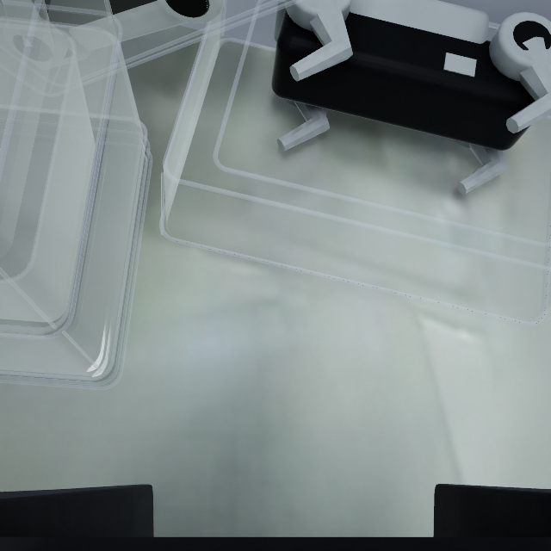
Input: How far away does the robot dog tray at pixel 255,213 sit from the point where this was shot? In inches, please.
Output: 8.8 in
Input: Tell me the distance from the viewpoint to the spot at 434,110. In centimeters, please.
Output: 25.0 cm
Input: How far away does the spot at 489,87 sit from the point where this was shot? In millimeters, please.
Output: 235 mm
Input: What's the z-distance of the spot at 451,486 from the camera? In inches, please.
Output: 4.2 in
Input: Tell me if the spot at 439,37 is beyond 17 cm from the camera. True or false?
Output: true
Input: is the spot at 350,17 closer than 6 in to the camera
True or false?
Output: false
